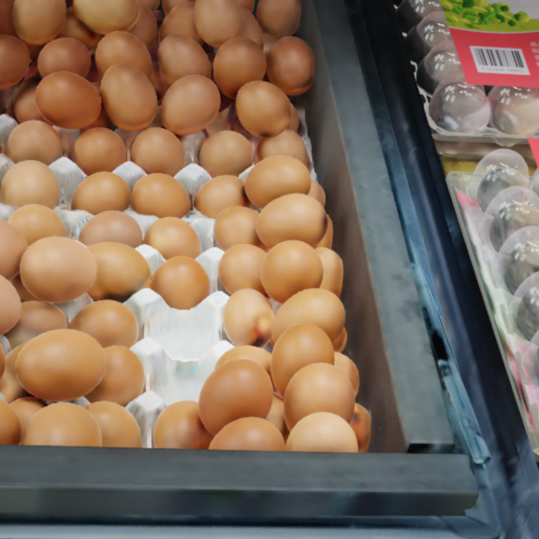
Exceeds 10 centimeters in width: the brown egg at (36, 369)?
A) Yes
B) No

B

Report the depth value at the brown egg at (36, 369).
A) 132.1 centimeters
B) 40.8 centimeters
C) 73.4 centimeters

C

